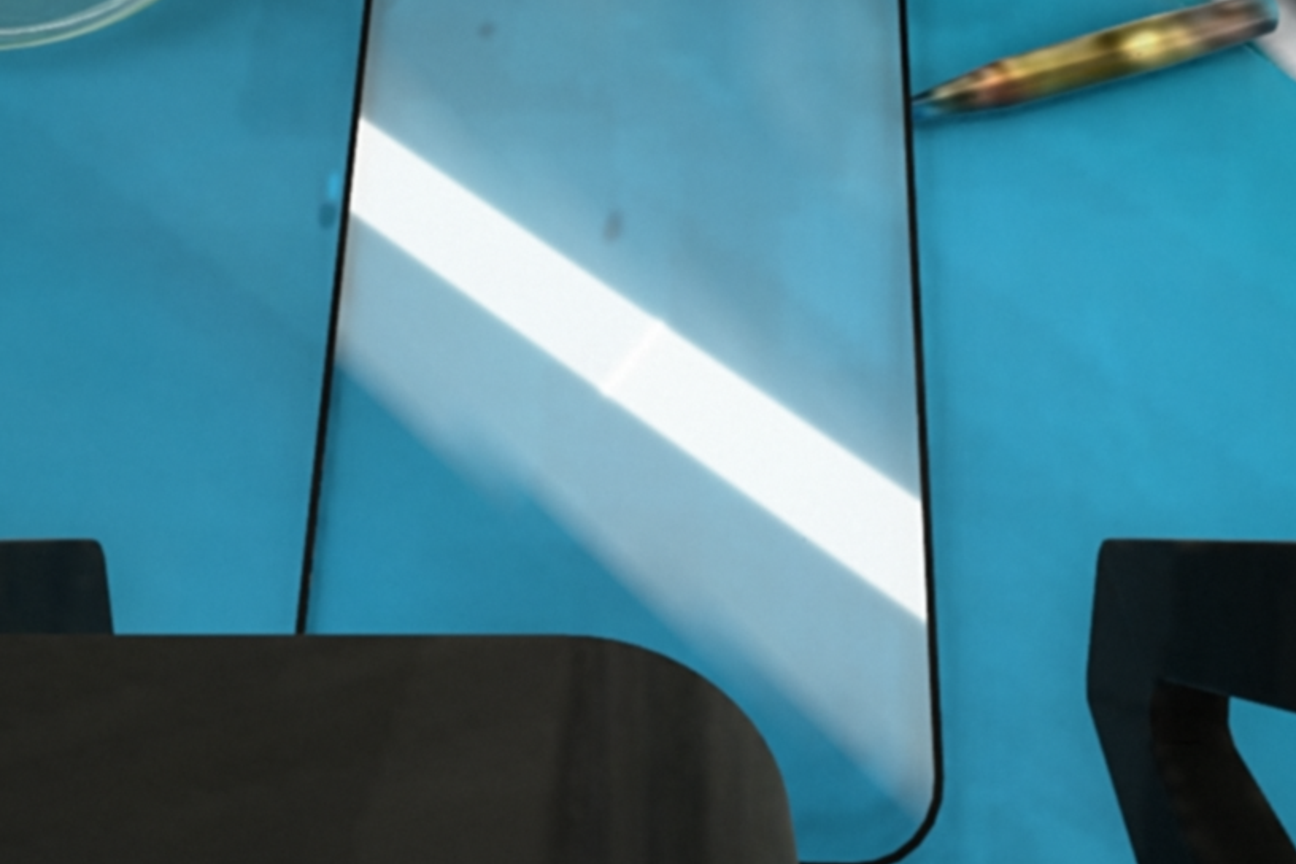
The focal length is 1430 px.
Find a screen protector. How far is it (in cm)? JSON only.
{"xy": [653, 401], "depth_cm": 16.7}
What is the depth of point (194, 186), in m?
0.18
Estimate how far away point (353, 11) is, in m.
0.19
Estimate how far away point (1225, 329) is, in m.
0.18
